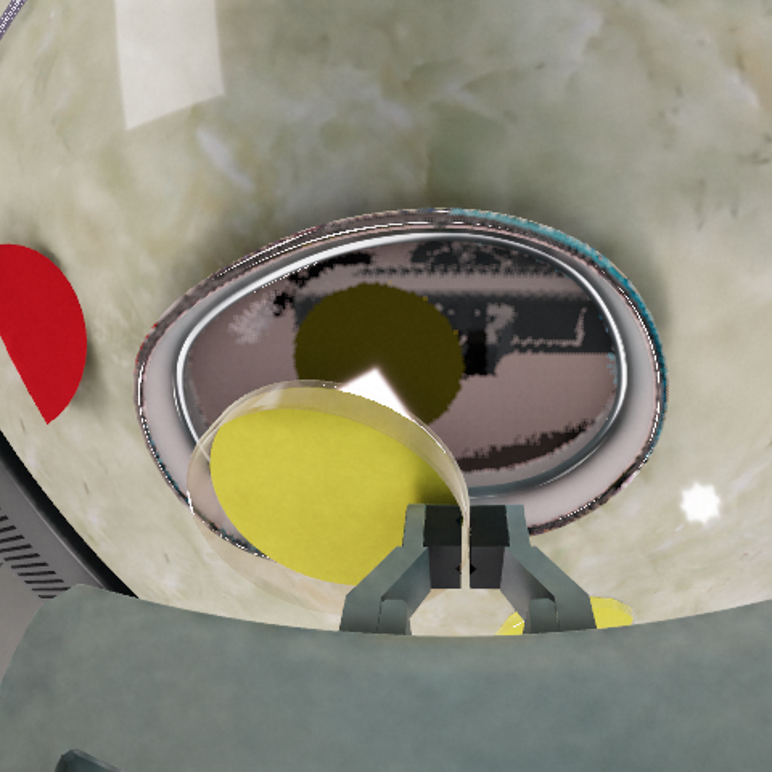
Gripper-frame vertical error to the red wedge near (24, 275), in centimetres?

7.1 cm up.

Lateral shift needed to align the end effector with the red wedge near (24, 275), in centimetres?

18.0 cm left.

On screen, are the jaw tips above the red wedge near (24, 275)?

No.

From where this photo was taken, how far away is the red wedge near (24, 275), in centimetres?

13.1 cm.

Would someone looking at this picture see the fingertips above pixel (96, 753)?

Yes.

